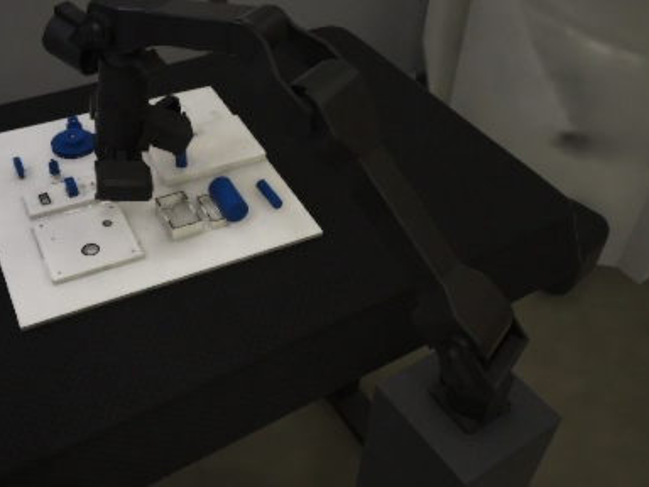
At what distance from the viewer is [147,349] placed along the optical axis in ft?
2.685

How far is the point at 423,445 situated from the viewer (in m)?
0.771

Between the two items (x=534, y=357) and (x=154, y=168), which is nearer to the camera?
(x=154, y=168)

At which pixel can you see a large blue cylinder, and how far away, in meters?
[239, 208], 0.957 meters

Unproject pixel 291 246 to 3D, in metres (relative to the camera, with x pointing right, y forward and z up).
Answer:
(-0.042, 0.954, -0.003)

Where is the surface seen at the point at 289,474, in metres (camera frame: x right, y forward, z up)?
(-0.072, 1.539, -0.476)

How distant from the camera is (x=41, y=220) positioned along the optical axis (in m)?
0.947

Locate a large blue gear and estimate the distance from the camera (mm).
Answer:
(63, 139), 1040 mm

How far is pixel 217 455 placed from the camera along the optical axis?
1.556 metres

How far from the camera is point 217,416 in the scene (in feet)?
2.661

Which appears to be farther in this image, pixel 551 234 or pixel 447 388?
pixel 551 234

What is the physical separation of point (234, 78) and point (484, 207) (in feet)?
1.564

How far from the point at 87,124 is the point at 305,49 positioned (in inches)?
20.70

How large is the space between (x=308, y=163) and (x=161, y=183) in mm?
214

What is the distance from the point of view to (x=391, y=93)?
1.234 m

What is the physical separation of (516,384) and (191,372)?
1.159 ft

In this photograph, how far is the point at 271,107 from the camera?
667 mm

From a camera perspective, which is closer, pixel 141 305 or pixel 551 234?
pixel 141 305

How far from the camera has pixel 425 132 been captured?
3.803 feet
